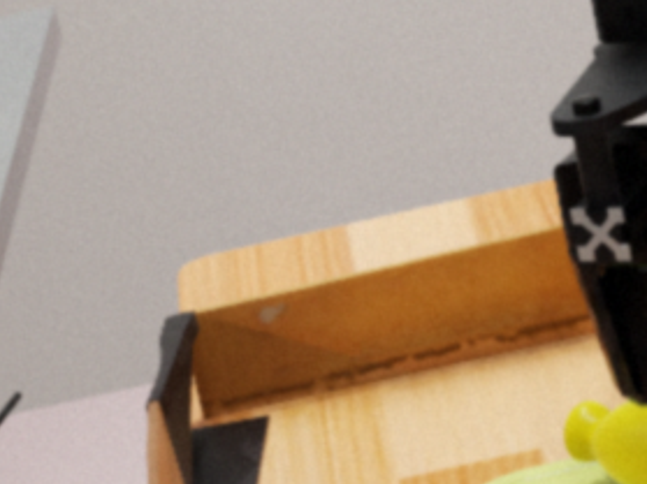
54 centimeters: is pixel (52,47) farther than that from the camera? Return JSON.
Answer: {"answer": true}
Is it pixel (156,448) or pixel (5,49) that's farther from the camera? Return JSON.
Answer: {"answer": "pixel (5,49)"}
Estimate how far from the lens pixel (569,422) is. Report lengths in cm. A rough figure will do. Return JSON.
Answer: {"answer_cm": 72}
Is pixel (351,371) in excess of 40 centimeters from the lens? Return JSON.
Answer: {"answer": true}
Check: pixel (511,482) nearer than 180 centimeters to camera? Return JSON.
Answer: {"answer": true}
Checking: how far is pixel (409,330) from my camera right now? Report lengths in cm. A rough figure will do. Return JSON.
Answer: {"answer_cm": 83}
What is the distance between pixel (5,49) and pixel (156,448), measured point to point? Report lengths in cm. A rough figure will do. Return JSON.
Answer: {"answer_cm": 43}
